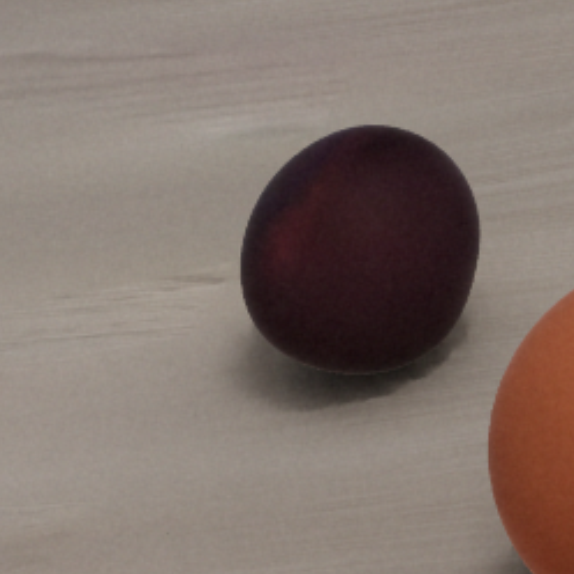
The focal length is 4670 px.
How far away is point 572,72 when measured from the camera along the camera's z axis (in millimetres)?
1111

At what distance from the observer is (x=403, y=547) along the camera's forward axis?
93.7 centimetres

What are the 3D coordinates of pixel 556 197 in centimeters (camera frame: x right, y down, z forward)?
(6.1, -2.0, 105.6)

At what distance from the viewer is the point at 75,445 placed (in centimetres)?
101.0

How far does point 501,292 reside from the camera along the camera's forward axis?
40.25 inches

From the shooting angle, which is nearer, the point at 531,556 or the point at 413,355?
the point at 531,556

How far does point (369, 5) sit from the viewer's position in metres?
1.175

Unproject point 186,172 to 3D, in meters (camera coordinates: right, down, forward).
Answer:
(-0.024, -0.027, 1.116)

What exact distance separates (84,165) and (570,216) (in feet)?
0.472

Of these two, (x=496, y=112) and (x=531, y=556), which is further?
(x=496, y=112)

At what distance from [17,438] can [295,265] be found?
0.271 ft

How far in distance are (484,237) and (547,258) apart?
0.022 m

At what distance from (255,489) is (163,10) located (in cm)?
25.9

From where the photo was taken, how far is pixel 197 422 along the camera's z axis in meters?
1.005

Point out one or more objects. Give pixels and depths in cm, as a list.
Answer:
- dark purple plum (327,251): 97.4 cm

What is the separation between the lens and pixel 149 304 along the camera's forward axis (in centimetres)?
106.0

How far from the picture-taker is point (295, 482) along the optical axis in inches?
38.26
